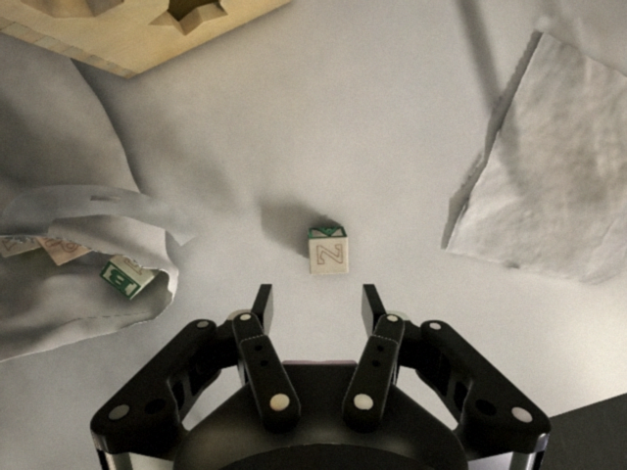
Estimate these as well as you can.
In which direction and by how much should the end effector translate sideways to align with the crumpled white paper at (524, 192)? -> right by 17.0 cm
How far forward of the tool tip is the crumpled white paper, along the tool axis? -> 6.8 cm
To center the gripper on the alphabet block at (333, 242), go left or right? -> right
Horizontal alignment with the spot at (55, 71) requires moving which way, left or right? -> left
What's the along-axis gap between the gripper tips and the alphabet block at (333, 242)? -> 3.9 cm
